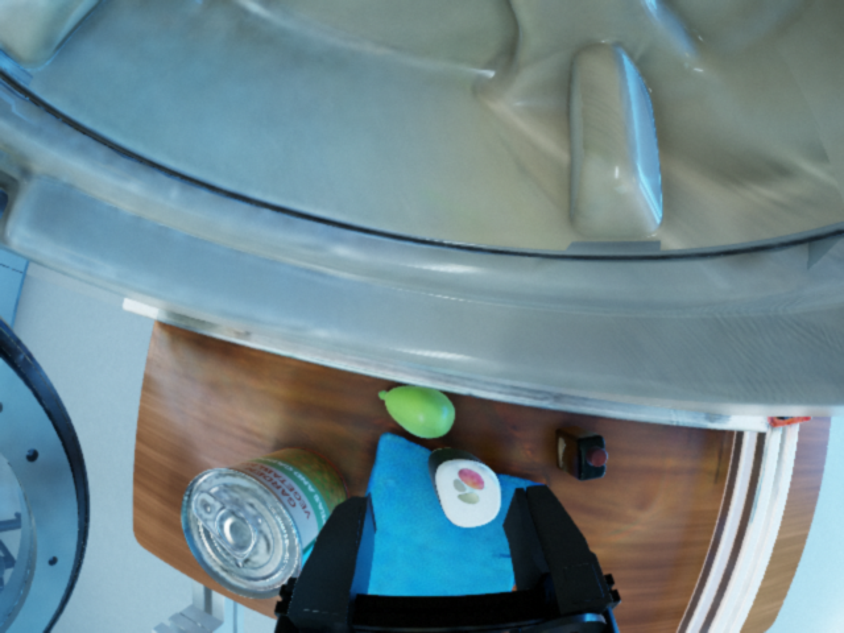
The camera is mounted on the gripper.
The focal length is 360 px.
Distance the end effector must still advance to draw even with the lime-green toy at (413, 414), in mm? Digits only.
65
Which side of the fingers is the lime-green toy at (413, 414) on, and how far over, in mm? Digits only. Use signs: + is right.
-11
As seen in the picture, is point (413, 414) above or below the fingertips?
above
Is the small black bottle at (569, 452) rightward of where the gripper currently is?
yes
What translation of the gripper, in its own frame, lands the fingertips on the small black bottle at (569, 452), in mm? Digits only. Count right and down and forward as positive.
72, 24, 51
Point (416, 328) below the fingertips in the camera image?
no
